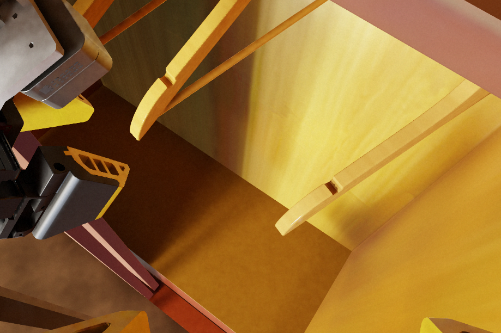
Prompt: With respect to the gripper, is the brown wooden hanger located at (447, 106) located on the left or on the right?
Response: right

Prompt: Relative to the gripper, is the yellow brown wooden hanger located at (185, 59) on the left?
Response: Yes.

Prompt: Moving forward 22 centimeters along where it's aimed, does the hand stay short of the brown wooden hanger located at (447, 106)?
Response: Yes.

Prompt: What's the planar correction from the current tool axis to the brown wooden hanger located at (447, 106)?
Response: Right by 14.0 centimeters, down by 2.5 centimeters.

